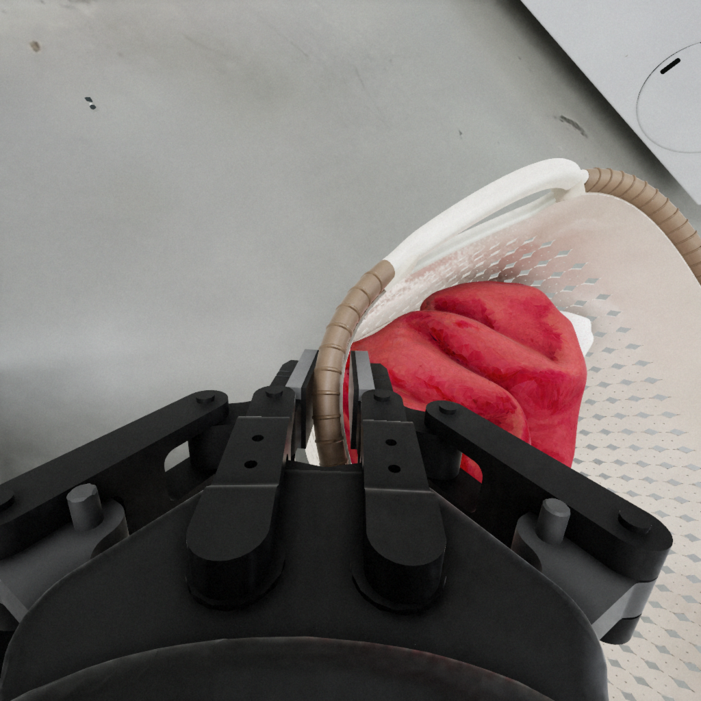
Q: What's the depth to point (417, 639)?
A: 53 millimetres.
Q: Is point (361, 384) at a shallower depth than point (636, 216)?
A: Yes.
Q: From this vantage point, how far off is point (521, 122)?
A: 438 millimetres.
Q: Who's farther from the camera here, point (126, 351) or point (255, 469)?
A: Point (126, 351).
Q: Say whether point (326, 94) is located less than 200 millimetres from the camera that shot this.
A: No.
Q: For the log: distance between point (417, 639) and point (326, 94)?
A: 421 millimetres.
